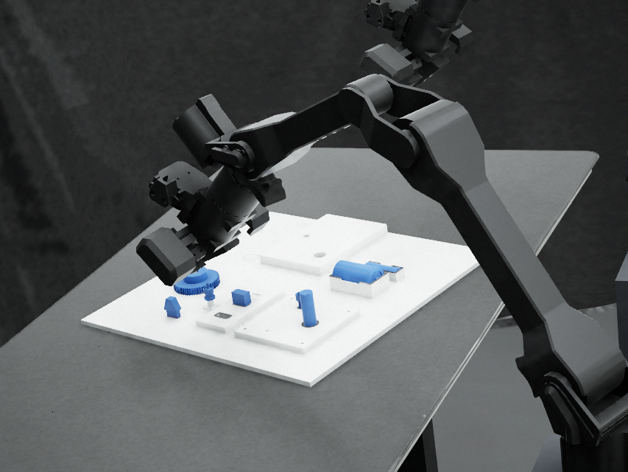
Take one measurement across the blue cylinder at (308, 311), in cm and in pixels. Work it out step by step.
Physical size ≈ 4.5 cm
Edges: (305, 289), (310, 326)
Size in pixels = √((310 − 305)² + (326 − 289)²) = 37 px
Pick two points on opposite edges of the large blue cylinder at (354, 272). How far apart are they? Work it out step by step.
Physical size ≈ 6.1 cm
Edges: (333, 268), (379, 277)
Size in pixels = √((379 − 333)² + (277 − 268)²) = 47 px
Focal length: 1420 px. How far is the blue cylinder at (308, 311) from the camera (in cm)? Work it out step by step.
Depth = focal length × physical size / size in pixels = 1420 × 4.5 / 37 = 172.7 cm
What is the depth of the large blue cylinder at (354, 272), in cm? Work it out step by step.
Depth = focal length × physical size / size in pixels = 1420 × 6.1 / 47 = 184.3 cm
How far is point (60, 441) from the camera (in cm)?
157.2
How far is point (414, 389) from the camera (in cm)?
155.9
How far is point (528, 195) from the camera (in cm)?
202.6
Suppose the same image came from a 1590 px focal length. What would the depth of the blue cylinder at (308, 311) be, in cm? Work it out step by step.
Depth = focal length × physical size / size in pixels = 1590 × 4.5 / 37 = 193.4 cm
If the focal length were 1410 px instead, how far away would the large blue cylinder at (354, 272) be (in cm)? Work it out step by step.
Depth = focal length × physical size / size in pixels = 1410 × 6.1 / 47 = 183.0 cm
